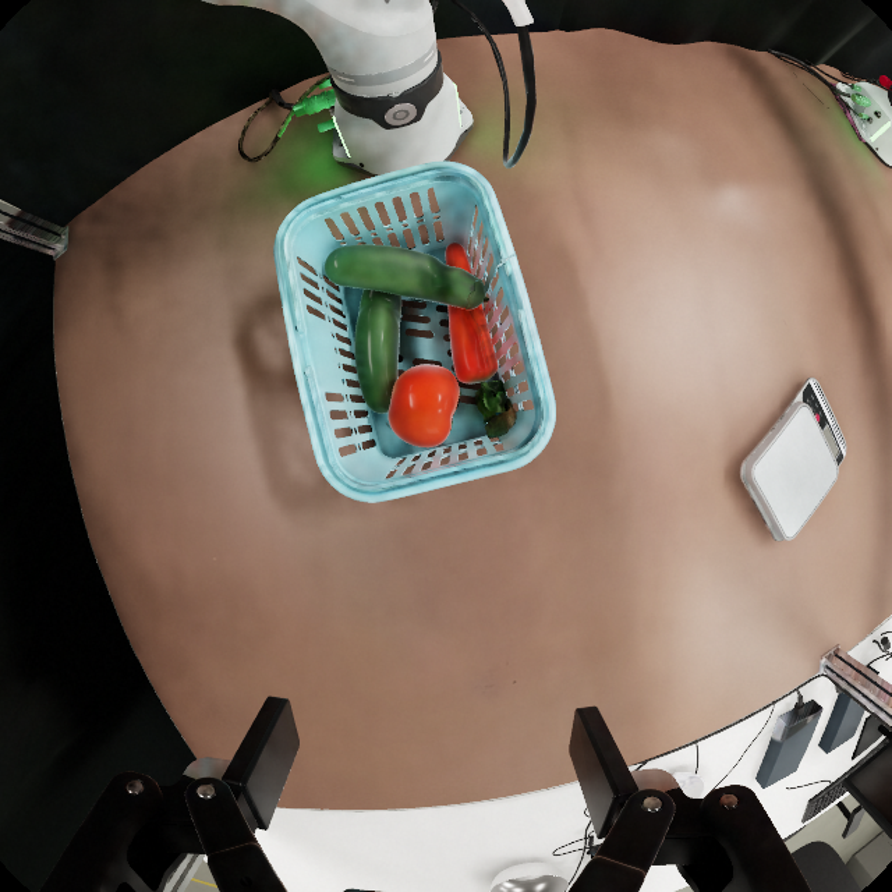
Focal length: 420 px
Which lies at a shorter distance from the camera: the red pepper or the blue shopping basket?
The blue shopping basket

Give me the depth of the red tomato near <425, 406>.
0.38 m

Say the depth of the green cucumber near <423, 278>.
0.39 m

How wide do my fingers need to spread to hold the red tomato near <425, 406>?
0.06 m

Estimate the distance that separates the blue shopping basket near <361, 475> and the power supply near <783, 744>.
0.88 m

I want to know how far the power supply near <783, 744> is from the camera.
0.45 m

